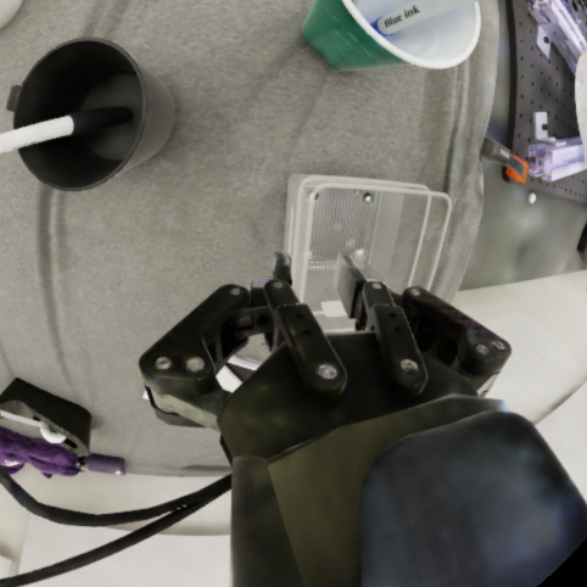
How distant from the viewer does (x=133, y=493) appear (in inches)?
16.71

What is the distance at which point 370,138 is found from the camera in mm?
233

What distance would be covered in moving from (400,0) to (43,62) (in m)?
0.236

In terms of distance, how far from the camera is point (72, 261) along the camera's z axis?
226 millimetres

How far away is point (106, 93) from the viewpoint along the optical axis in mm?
140

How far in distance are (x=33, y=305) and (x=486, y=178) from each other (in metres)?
0.552

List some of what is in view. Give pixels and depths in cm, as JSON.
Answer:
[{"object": "clear case", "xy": [296, 212], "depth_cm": 17.5}, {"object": "white marker", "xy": [32, 133], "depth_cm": 8.9}, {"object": "black tape dispenser", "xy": [54, 413], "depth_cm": 28.9}]

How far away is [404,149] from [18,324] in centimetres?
47.9

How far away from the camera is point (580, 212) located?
1.233 ft

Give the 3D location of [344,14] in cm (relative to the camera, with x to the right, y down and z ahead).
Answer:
(3.0, -13.6, 9.6)

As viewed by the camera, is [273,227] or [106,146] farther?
[273,227]

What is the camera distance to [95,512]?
1.193 feet

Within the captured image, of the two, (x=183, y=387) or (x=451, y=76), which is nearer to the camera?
(x=183, y=387)

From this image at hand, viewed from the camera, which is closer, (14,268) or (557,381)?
(14,268)

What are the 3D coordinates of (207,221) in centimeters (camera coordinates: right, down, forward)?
(-7.4, -6.2, 24.0)

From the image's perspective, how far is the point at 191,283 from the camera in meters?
0.269

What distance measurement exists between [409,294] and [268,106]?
0.182 meters

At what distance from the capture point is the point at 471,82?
20.0 cm
